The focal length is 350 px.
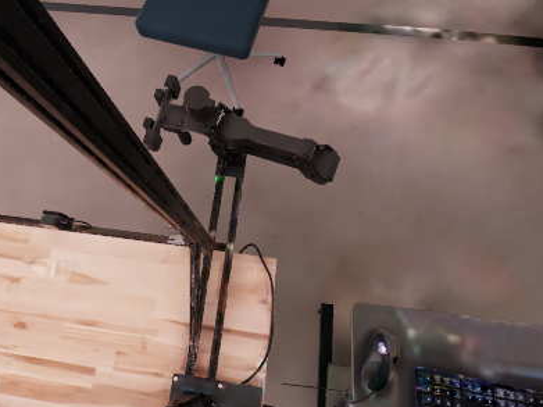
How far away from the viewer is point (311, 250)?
5.784ft

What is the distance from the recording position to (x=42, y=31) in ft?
0.531

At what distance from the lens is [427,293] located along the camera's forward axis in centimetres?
174.4

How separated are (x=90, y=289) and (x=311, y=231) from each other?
3.718 feet

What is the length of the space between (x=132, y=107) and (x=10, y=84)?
195.4cm

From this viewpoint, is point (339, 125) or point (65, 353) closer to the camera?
point (65, 353)

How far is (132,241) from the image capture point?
0.914m

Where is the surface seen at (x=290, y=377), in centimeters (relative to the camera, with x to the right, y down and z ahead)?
(7.4, 76.4, 161.6)

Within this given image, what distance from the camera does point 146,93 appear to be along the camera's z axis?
1.940 m

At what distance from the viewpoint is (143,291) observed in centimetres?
88.4

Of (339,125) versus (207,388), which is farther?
(339,125)

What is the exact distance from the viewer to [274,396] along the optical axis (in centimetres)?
159.2

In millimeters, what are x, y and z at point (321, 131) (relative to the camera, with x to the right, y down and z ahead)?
(267, -409, 1934)

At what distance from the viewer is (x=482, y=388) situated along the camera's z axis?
78.9 cm

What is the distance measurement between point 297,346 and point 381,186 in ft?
2.932

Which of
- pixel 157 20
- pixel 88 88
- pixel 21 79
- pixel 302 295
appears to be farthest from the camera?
pixel 302 295

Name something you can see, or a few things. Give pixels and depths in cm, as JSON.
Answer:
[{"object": "mouse", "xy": [383, 345], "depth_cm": 78.1}]

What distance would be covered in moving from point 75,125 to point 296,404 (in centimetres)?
168.0
